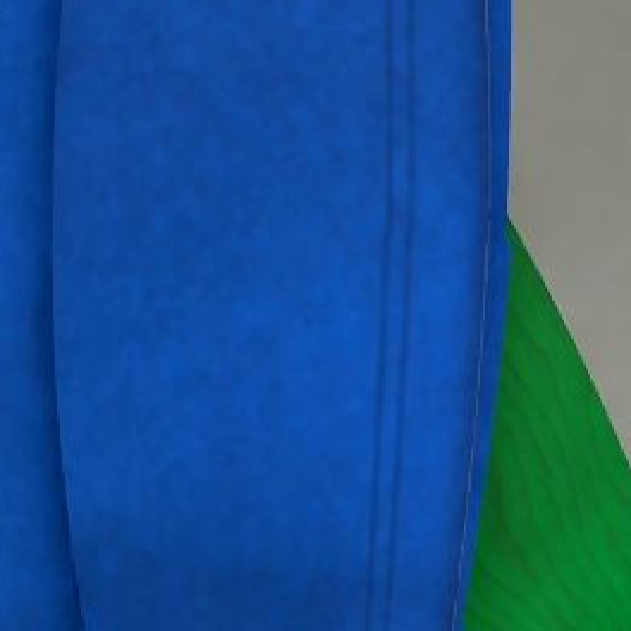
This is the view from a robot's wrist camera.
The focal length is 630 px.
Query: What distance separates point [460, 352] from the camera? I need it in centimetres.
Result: Point [460, 352] has a depth from the camera of 10.7 cm.
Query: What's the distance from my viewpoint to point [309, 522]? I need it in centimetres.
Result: The z-distance from the camera to point [309, 522] is 10.6 cm.
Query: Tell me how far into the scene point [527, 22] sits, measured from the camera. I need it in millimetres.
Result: The distance between the lens and point [527, 22] is 221 mm.
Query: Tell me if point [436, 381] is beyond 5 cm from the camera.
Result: Yes.
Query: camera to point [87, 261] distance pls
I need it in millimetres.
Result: The camera sees point [87, 261] at a depth of 98 mm.
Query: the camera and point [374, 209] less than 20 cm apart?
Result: Yes.
